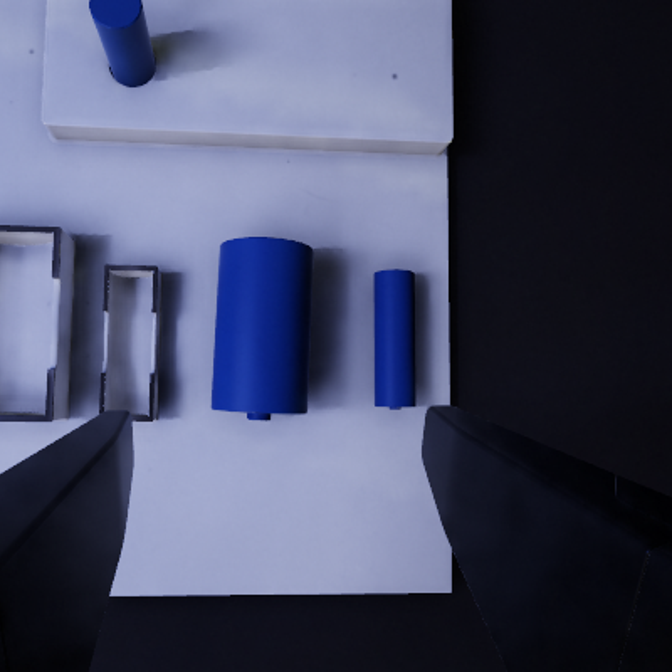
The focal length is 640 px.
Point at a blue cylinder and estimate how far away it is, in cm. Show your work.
Position in the image: (399, 311)
Opposite edges: (393, 269), (395, 409)
Size in the image = √((395 − 393)² + (409 − 269)²) = 140 px
Real size ≈ 5.0 cm
Distance = focal length × real size ÷ size in the image = 640 × 5.0 ÷ 140 = 22.9 cm
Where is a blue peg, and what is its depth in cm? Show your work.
Position in the image: (138, 69)
Opposite edges: (102, 46), (149, 35)
Size in the image = √((149 − 102)² + (46 − 35)²) = 48 px
Real size ≈ 1.5 cm
Distance = focal length × real size ÷ size in the image = 640 × 1.5 ÷ 48 = 20.0 cm
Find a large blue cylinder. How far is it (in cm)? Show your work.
Position in the image: (249, 308)
Opposite edges: (259, 419), (266, 237)
Size in the image = √((266 − 259)² + (419 − 237)²) = 182 px
Real size ≈ 6.1 cm
Distance = focal length × real size ÷ size in the image = 640 × 6.1 ÷ 182 = 21.5 cm
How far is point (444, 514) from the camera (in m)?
0.101
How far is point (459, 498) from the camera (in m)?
0.095
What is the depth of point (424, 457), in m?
0.110
